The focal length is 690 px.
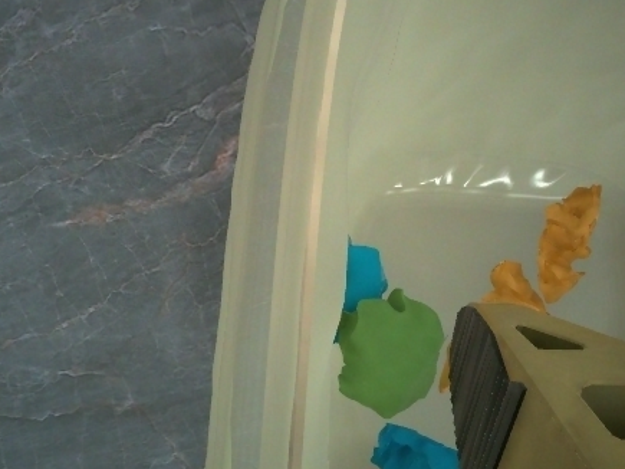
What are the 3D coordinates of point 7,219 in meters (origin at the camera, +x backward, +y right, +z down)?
(-0.363, -0.164, -0.008)

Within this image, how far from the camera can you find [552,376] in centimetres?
7.0

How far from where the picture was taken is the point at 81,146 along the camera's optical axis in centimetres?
36.9

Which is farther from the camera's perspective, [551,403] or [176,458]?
[176,458]

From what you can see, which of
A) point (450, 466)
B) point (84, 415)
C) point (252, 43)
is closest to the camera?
point (450, 466)

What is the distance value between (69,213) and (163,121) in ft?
0.233

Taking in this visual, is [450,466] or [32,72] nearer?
[450,466]

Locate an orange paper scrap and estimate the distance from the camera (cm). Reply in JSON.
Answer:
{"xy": [579, 219], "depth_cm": 35.9}

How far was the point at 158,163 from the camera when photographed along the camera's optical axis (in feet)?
1.223

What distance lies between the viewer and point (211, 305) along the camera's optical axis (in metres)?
0.369

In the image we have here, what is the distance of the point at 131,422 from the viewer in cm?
36.1

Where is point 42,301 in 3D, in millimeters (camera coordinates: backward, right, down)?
(-361, -144, 36)

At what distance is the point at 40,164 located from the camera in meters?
0.367

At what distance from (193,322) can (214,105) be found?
11.9 centimetres

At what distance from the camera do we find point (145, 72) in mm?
376

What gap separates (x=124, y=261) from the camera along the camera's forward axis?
36.7 centimetres

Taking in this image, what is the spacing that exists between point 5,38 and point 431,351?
279mm

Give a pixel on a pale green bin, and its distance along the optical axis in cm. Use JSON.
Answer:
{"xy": [306, 292], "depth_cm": 7.6}

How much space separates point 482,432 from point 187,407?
11.92 inches

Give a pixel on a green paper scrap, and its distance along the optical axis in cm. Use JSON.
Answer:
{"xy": [384, 373], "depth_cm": 30.5}
